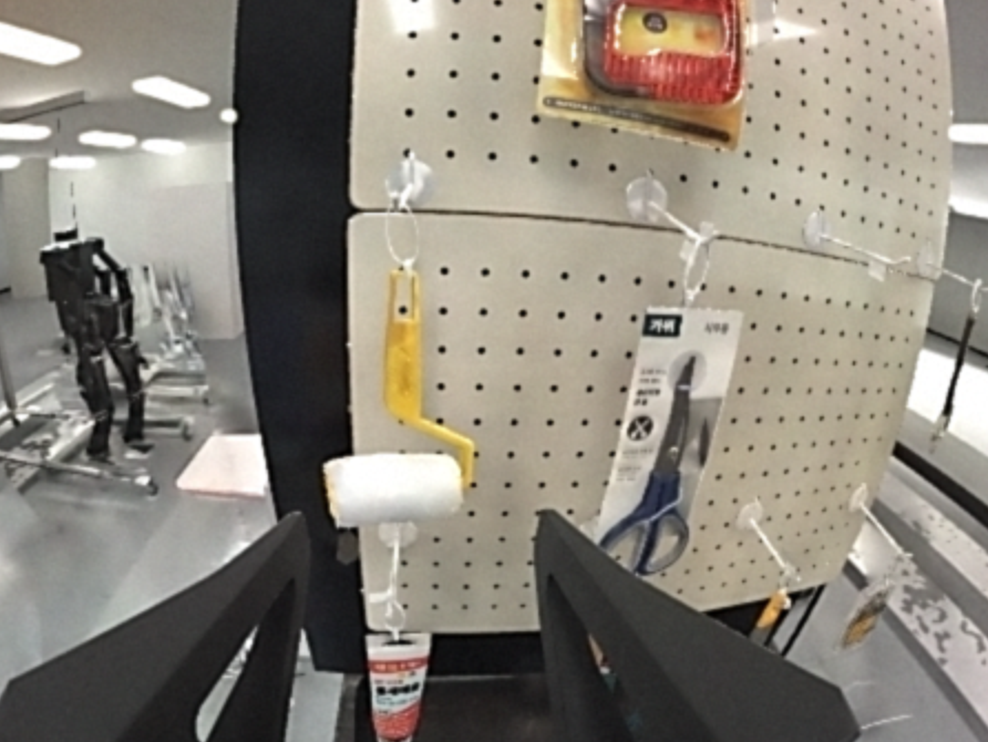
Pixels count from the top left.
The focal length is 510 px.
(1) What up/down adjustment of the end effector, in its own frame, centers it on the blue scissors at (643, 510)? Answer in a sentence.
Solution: In gripper coordinates, the vertical correction needed to align with the blue scissors at (643, 510) is 14 centimetres down.
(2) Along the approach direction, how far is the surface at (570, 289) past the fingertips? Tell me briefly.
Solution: Approx. 26 centimetres.
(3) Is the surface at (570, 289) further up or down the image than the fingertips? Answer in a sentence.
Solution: In the image, the surface at (570, 289) appears further up.
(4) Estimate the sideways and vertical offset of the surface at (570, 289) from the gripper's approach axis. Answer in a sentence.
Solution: To center the surface at (570, 289) on the tool axis, the gripper moves 10 centimetres right and 2 centimetres down.
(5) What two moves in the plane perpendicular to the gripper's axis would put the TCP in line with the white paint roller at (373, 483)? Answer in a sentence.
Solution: The gripper should go 3 centimetres left and 11 centimetres down.
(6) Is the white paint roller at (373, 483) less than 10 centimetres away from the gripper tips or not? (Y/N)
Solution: N.
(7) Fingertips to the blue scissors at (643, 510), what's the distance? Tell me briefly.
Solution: 26 centimetres.
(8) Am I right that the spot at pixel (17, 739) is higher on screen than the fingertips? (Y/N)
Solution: N.
